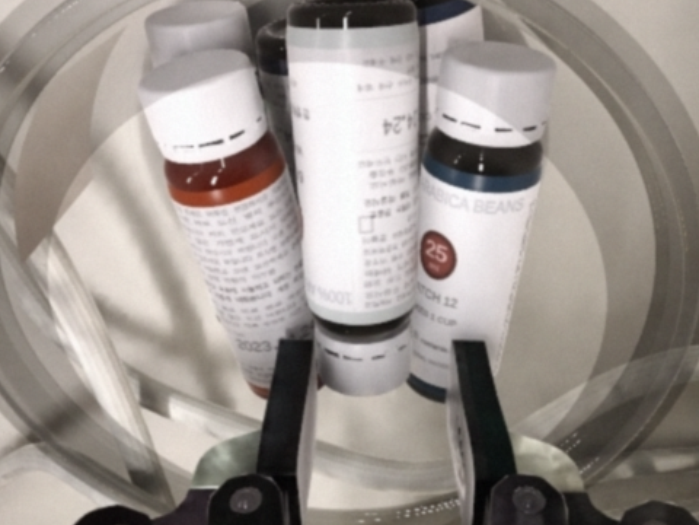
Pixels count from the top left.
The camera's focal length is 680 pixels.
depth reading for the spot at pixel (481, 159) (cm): 12.4
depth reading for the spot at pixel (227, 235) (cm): 13.2
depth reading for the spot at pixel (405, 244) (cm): 13.2
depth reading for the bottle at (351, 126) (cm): 11.9
